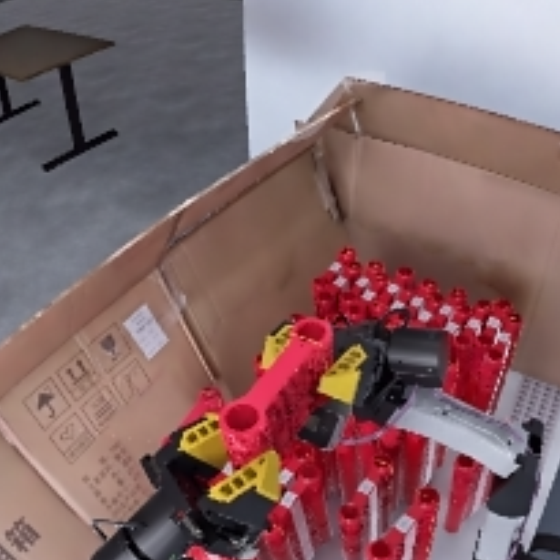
distance from camera to pixel (206, 427)	19.3 in
closer: pixel (544, 157) or pixel (299, 402)	pixel (299, 402)
deeper object, pixel (340, 241) vs pixel (452, 192)	pixel (340, 241)
